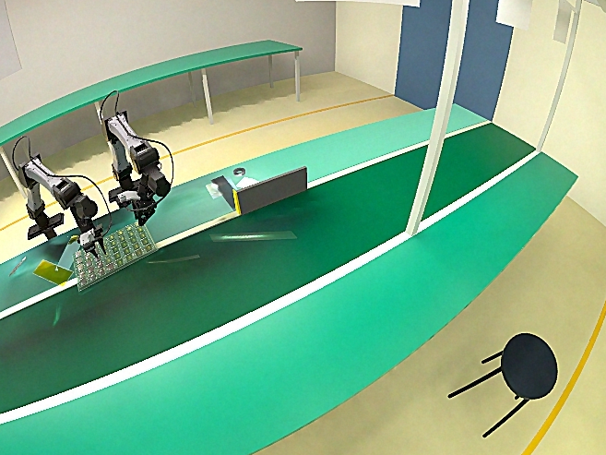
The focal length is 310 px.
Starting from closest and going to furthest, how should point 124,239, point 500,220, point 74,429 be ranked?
point 74,429
point 124,239
point 500,220

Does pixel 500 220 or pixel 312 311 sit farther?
pixel 500 220

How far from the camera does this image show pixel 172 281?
922 millimetres

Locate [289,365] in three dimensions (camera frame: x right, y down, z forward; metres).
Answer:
(-0.032, 0.349, 0.733)

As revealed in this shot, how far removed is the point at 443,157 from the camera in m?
1.481

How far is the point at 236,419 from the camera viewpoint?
626 mm

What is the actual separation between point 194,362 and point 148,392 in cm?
15.3

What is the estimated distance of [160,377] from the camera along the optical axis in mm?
689

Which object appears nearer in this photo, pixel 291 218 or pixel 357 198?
pixel 291 218

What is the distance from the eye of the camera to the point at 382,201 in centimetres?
121.0

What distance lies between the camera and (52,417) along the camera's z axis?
545 millimetres

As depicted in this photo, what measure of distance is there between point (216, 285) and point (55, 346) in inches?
22.95

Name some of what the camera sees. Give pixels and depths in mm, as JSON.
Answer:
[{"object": "clear plastic module tray", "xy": [124, 257], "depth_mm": 974}, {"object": "clear plastic strip", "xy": [72, 246], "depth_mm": 1016}, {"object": "rectangular block", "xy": [245, 201], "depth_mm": 1121}]

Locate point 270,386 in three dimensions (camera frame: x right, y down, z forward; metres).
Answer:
(-0.076, 0.389, 0.692)

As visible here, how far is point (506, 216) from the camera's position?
1.146 metres

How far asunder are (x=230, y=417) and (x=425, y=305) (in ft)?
2.032

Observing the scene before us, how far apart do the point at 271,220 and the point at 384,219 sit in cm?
41.7

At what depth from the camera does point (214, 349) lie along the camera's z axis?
0.760m
